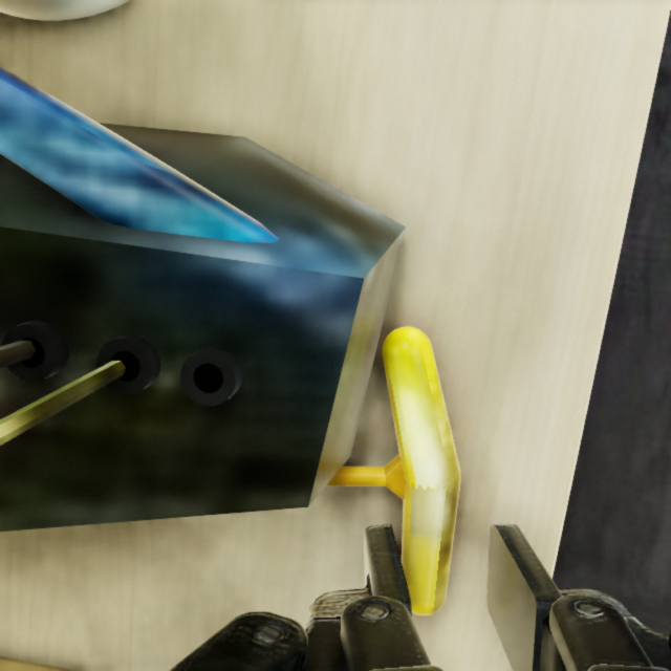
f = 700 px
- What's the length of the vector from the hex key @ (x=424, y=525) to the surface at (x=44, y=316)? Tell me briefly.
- Approximately 94 mm.
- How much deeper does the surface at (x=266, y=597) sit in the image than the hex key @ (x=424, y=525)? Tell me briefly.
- 25 mm, approximately.
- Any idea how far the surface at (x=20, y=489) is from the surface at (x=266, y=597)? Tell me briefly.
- 76 mm or so.
